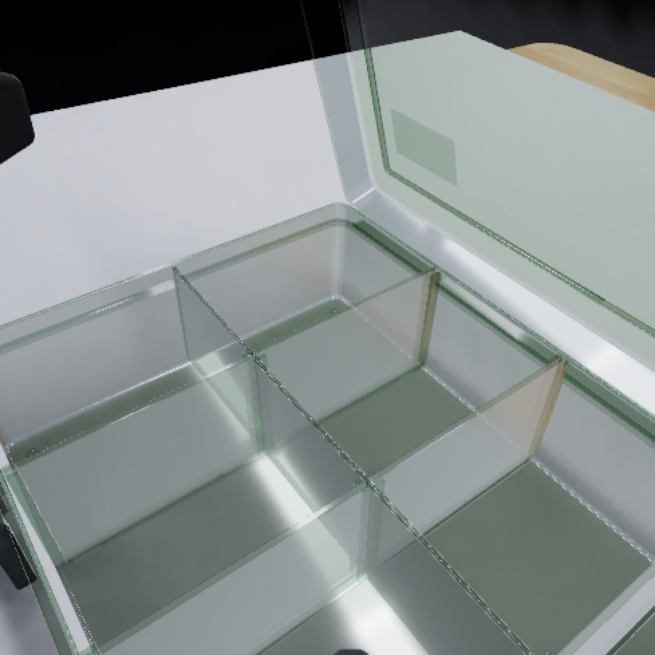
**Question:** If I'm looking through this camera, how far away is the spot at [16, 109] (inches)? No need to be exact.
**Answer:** That's 5 inches.

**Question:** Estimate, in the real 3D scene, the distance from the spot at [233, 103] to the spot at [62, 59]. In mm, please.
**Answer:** Somewhere around 979 millimetres.

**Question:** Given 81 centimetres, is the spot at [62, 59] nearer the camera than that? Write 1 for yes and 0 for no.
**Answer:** 0

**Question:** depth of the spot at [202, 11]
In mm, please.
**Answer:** It's roughly 1206 millimetres from the lens.

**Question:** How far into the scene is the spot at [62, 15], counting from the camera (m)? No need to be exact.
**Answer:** Around 1.13 metres.

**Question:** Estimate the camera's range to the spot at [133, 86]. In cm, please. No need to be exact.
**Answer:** Estimated at 125 centimetres.

